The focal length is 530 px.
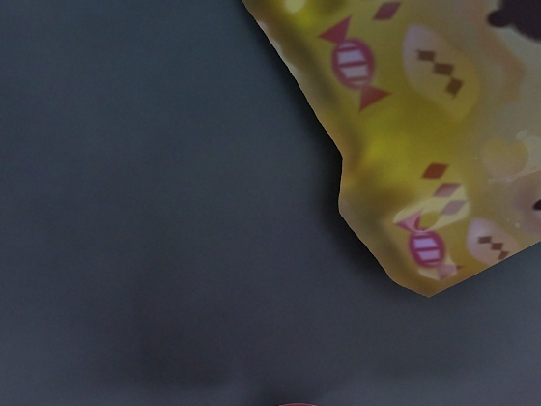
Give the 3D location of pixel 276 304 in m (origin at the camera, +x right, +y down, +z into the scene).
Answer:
(0.001, 0.019, 0.099)

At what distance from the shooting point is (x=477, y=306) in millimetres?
99

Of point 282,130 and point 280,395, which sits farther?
point 280,395

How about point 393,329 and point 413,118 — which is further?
point 393,329

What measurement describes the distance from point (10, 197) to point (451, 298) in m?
0.080

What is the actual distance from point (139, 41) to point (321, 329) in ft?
0.197

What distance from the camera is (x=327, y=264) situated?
0.314 feet

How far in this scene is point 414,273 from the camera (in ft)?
0.290

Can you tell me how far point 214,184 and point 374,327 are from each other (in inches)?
1.61

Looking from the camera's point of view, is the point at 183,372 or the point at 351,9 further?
the point at 183,372

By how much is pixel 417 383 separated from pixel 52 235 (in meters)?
0.075

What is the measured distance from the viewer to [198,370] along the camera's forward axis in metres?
0.105

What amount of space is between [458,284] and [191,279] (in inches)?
1.91

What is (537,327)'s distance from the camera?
10.1 cm

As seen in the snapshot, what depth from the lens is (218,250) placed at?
3.73 inches

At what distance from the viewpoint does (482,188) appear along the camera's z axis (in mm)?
82

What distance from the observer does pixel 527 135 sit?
0.077 m

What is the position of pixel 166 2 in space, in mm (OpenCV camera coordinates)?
(-15, -30, 79)

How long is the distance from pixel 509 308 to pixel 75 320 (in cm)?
8.1

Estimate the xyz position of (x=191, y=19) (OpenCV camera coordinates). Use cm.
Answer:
(-1.2, -2.7, 8.0)

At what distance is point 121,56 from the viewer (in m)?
0.082
